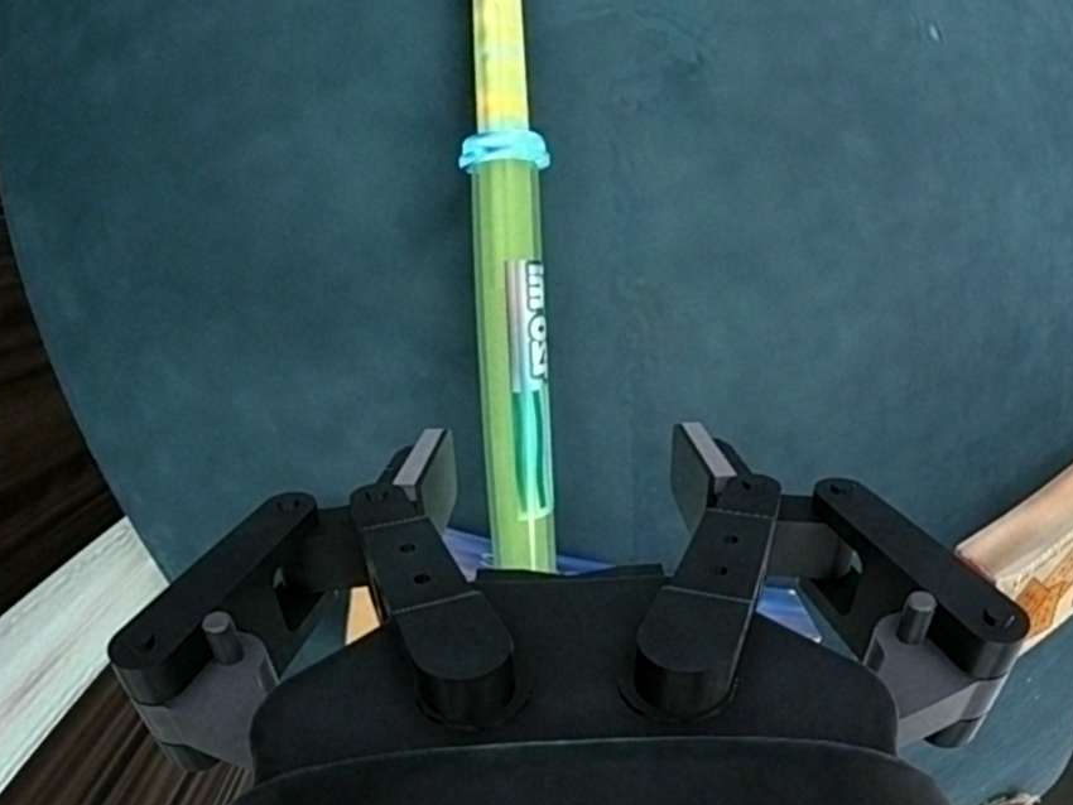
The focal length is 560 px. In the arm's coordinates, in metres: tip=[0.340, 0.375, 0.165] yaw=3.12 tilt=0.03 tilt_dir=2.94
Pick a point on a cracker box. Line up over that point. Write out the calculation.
Cracker box: pixel (1024, 560)
Spot straight below the gripper: (554, 385)
Error right in the image ≈ 0.255 m
Error up in the image ≈ -0.107 m
Image right, in the arm's axes = (cos(yaw), sin(yaw)) = (cos(3.12), sin(3.12)) = (-1.000, 0.022)
Image up, in the arm's axes = (-sin(yaw), cos(yaw)) = (-0.022, -1.000)
Move = error right × image right + error up × image up = 0.255 × (-1.000, 0.022) + (-0.107) × (-0.022, -1.000) = (-0.253, 0.113) m
New position = tip + move = (0.340, 0.375) + (-0.253, 0.113) = (0.087, 0.488) m
Distance to move = √((-0.253)² + 0.113²) = 0.277 m
Lined up before the move (within 0.02 m)? 0.277 ≥ 0.02, so no
